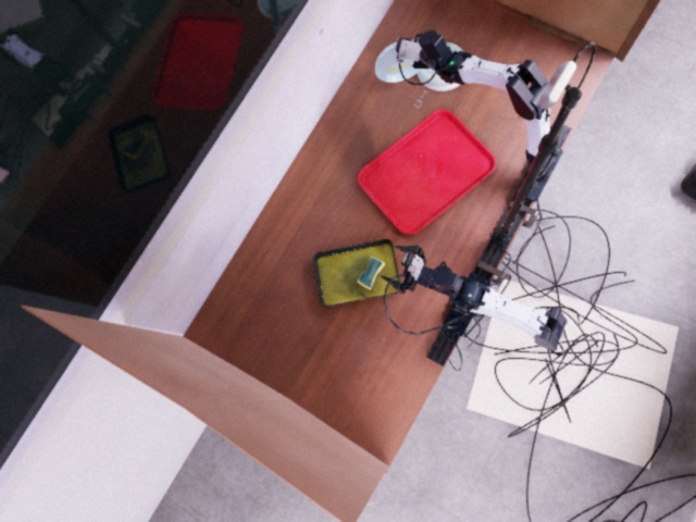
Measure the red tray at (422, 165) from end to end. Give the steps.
Real size ≈ 40.8 cm
Edge pixels: (379, 208), (472, 134)
Size in the image = √((472 − 379)² + (208 − 134)²) = 119 px
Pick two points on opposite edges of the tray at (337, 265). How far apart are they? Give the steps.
Real size ≈ 27.0 cm
Edge pixels: (316, 281), (396, 265)
Size in the image = √((396 − 316)² + (281 − 265)²) = 82 px
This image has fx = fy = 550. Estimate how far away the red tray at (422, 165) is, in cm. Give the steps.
Depth = focal length × real size / size in the image = 550 × 40.8 / 119 = 188.6 cm
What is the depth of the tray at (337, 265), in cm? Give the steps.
Depth = focal length × real size / size in the image = 550 × 27.0 / 82 = 181.1 cm
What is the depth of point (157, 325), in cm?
168.1
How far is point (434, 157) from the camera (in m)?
1.892
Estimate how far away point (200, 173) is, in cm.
157.0
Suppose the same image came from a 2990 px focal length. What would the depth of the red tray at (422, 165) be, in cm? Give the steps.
Depth = focal length × real size / size in the image = 2990 × 40.8 / 119 = 1025.1 cm
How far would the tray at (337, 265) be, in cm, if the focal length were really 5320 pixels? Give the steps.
Depth = focal length × real size / size in the image = 5320 × 27.0 / 82 = 1751.7 cm
